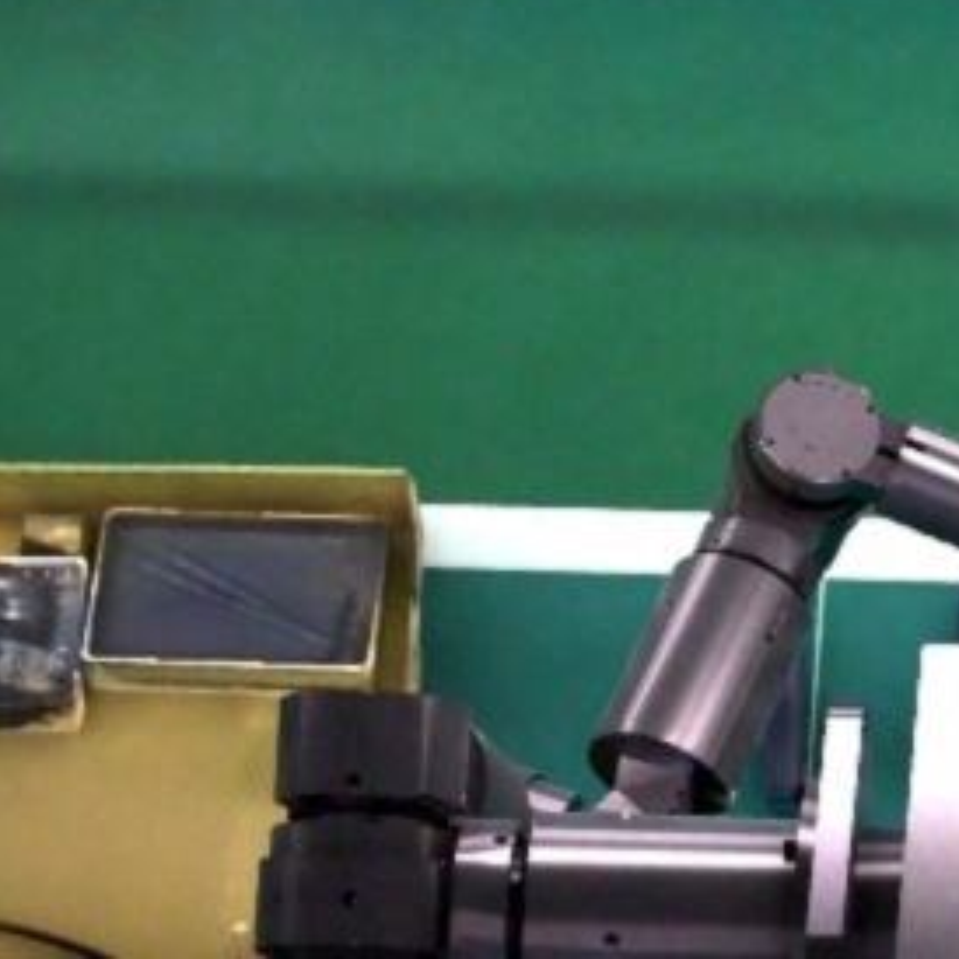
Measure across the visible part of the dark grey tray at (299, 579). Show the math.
Real size ≈ 15.3 cm
Edge pixels: (91, 598), (388, 608)
Size in pixels = √((388 − 91)² + (608 − 598)²) = 297 px
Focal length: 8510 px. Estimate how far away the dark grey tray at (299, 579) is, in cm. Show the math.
Depth = focal length × real size / size in pixels = 8510 × 15.3 / 297 = 438.4 cm
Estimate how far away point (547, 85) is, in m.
4.57
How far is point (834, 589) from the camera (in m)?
4.34
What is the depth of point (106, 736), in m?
4.29
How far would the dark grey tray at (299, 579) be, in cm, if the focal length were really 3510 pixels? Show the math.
Depth = focal length × real size / size in pixels = 3510 × 15.3 / 297 = 180.8 cm
